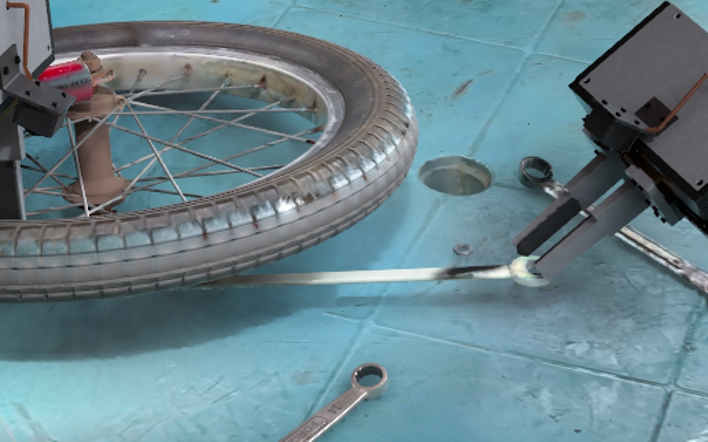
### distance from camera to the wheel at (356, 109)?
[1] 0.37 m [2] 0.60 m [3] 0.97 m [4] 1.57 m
4

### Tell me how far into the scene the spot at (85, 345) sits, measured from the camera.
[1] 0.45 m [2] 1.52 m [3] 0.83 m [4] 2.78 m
2

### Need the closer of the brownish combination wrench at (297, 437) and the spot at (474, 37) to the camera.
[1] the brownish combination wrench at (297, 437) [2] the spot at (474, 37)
1

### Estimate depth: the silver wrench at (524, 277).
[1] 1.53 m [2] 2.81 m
1

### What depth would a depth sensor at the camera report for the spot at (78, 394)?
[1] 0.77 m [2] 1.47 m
2

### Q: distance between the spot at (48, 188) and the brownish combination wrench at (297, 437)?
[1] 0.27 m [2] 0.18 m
1

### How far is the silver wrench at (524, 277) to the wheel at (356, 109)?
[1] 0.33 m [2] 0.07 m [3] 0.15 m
3

